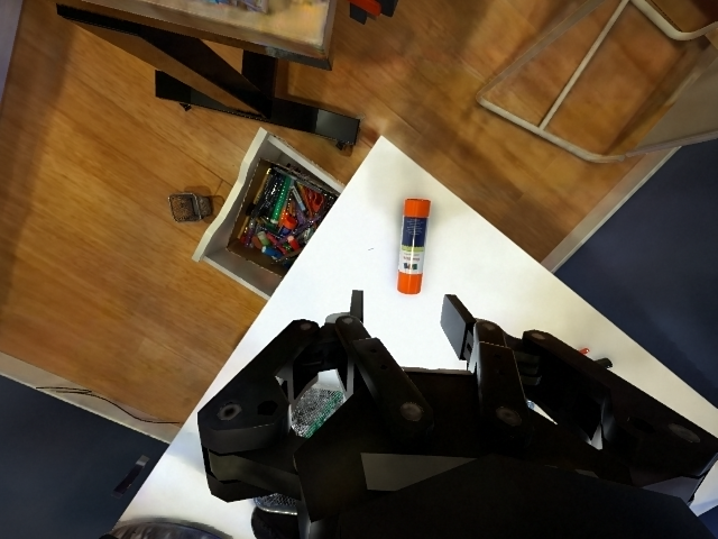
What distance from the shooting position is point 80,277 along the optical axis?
1.155 metres

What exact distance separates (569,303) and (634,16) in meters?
1.105

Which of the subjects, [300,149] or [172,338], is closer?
[300,149]

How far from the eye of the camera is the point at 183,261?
1.114 metres

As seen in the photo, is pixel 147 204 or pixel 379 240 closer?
pixel 379 240

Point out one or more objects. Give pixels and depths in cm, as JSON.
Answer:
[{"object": "mesh pen cup", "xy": [208, 210], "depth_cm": 101.2}, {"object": "grey framed furniture", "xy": [544, 40], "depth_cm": 53.0}]

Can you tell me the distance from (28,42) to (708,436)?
64.93 inches

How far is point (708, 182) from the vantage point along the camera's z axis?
28.28 inches

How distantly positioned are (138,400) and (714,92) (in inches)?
93.08

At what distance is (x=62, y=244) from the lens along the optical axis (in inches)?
43.73

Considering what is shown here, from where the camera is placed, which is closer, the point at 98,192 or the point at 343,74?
the point at 343,74

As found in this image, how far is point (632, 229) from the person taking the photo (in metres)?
0.826

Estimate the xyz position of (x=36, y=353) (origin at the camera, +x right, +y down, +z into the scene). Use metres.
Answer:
(-1.536, 0.398, 1.286)

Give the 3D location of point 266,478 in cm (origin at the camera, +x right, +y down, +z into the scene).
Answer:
(-2.4, 5.4, 7.0)

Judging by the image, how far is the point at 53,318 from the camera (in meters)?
1.223

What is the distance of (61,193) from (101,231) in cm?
18.8

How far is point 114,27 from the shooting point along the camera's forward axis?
1.106 ft

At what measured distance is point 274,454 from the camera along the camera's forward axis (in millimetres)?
71
